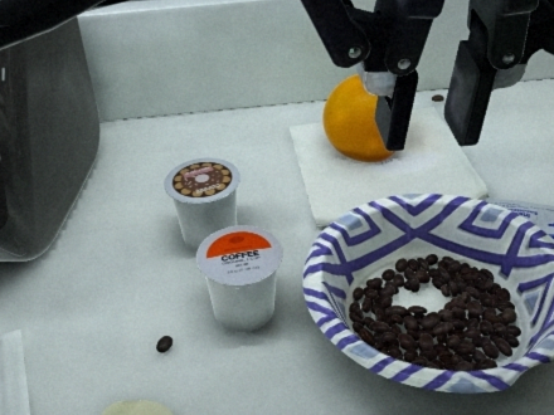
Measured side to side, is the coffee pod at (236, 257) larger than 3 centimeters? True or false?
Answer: true
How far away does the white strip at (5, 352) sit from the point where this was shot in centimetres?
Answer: roughly 43.3 centimeters
